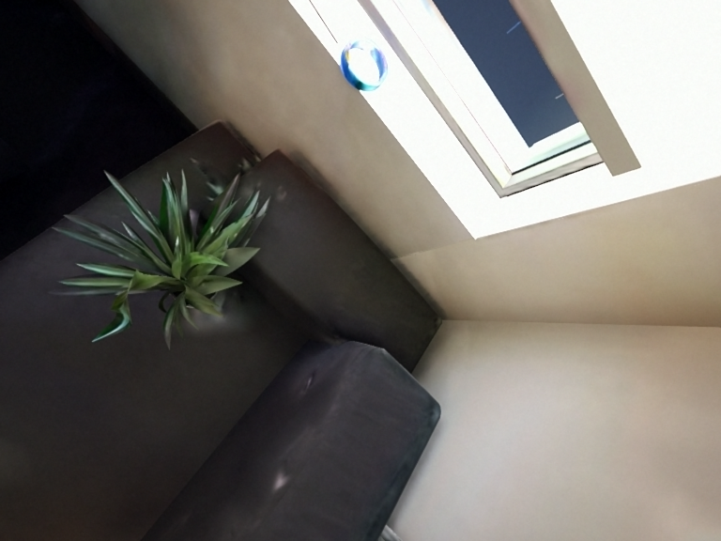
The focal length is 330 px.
Question: In this picture, how far from the camera is the spot at [444, 269]?
Answer: 89.9 cm

Question: depth from camera for the potted plant near [202, 271]
Answer: 66.6 cm

Question: Is the spot at [256, 225] nearer to the camera than the blue tape roll near [381, 58], or the other way round?
Answer: the blue tape roll near [381, 58]

Question: At what distance from the camera does the spot at [142, 112] appear?
Answer: 119.1 cm

Question: Check whether the distance from the camera to the spot at [71, 223] exceeds 30 cm.
Answer: yes

Question: Looking at this photo, what's the depth of the spot at [191, 508]?
Answer: 70.9 cm

